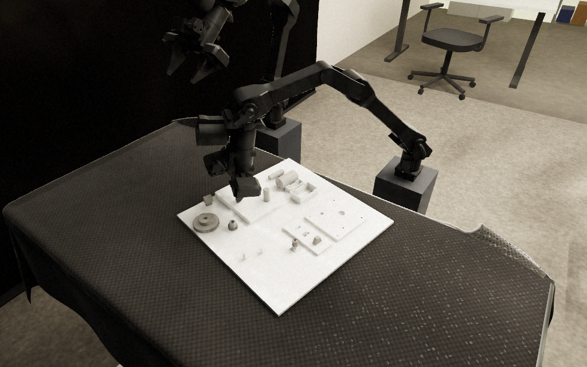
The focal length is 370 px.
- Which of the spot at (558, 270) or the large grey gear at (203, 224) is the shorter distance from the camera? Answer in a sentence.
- Pretty sure it's the large grey gear at (203, 224).
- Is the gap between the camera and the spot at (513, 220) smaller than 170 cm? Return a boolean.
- false
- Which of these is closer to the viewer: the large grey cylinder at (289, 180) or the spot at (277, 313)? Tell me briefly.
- Closer: the spot at (277, 313)
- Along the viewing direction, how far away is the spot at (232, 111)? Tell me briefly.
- Looks like 82.6 cm.
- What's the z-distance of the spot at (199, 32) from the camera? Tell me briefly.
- About 85.6 cm.
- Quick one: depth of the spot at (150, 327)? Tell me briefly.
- Around 68.2 cm.
